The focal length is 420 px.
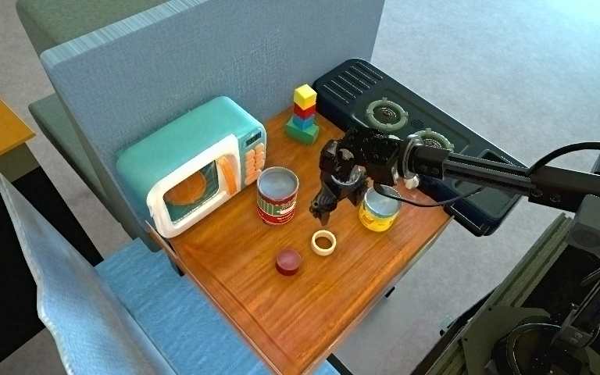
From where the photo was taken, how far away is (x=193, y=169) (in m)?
0.616

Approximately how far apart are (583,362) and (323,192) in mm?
402

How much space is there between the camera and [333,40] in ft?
2.870

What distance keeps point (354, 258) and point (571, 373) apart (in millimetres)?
333

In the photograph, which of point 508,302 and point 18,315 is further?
point 18,315

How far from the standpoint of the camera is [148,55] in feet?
1.844

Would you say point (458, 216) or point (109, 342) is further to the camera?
point (458, 216)

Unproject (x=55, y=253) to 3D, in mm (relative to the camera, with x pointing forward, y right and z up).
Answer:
(644, -374, -101)

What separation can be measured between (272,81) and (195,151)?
0.257m

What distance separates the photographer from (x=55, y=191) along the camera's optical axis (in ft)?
3.191

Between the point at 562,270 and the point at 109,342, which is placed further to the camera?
the point at 562,270

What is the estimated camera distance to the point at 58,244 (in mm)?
693

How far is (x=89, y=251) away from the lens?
1.200m

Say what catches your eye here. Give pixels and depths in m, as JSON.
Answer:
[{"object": "tomato sauce can", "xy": [271, 188], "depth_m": 0.700}, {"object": "green block", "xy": [305, 135], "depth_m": 0.837}, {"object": "round block", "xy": [288, 257], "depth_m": 0.692}, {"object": "teal toy microwave", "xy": [193, 153], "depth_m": 0.623}, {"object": "yellow cube", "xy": [307, 99], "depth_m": 0.766}, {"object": "ring", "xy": [319, 251], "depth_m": 0.706}]

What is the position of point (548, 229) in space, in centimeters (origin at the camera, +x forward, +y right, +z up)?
(78.0, 46.0, -7.7)

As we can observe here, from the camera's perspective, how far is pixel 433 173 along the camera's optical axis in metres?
0.443

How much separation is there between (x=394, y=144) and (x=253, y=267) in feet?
1.133

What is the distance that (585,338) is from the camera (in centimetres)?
47.7
